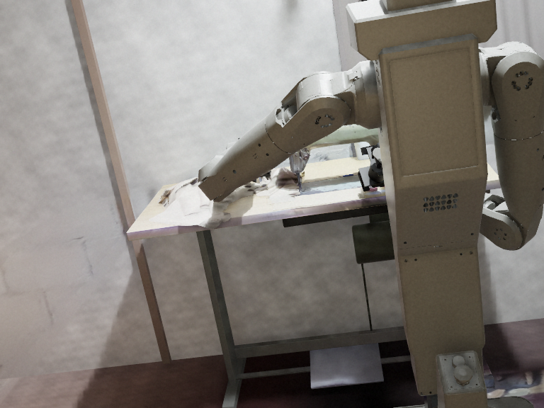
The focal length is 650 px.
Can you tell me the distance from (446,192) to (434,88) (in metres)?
0.218

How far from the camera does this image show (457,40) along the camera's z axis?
1.212 meters

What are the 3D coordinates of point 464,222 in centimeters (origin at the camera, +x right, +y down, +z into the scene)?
(41.9, 3.9, 142.0)

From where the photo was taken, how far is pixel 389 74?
1240mm

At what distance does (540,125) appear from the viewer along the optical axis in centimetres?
146.6

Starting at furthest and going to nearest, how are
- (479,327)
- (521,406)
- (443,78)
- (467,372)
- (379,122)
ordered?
(521,406), (479,327), (379,122), (467,372), (443,78)

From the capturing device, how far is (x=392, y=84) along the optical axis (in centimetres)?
124.8

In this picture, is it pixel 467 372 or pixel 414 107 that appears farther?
pixel 467 372

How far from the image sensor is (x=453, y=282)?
60.80 inches

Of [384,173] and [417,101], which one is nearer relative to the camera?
[417,101]

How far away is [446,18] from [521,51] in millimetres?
283

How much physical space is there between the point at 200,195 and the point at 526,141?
1.121 m

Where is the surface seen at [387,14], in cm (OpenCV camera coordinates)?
(21.5, -35.4, 122.0)

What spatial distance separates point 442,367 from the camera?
1.426m

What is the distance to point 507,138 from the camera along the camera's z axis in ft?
4.889

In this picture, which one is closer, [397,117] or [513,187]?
[397,117]

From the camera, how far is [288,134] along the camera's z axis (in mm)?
1517

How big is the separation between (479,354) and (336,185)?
0.845 m

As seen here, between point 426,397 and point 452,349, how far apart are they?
166mm

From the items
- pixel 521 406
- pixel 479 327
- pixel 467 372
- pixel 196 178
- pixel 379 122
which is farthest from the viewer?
pixel 196 178

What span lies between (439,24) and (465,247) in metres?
0.544

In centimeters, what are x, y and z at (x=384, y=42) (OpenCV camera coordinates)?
(21.3, -30.6, 123.1)

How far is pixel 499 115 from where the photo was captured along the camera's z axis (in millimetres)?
1498
